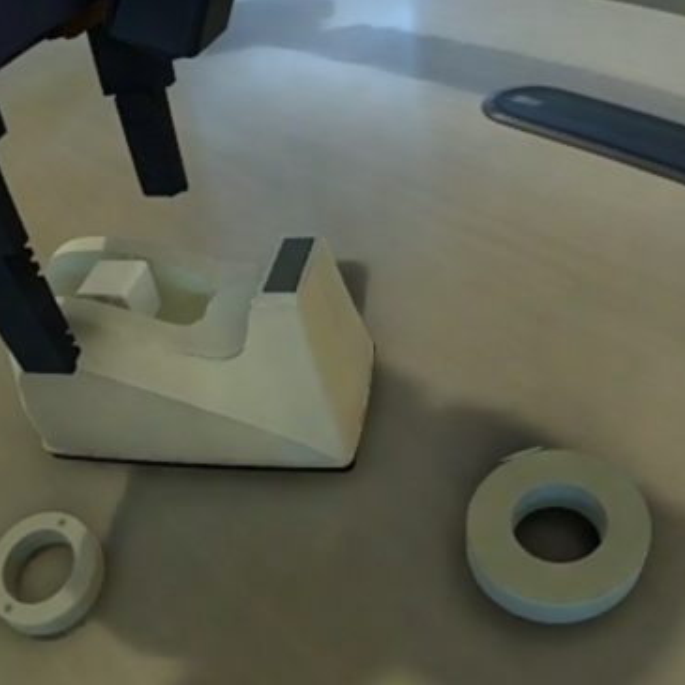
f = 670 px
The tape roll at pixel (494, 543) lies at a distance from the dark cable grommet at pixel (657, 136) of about 26.4 cm.
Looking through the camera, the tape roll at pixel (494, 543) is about 15.5 cm away.
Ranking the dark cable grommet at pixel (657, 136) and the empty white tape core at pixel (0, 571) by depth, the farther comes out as the dark cable grommet.
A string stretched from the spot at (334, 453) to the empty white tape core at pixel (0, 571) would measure 10.7 cm.
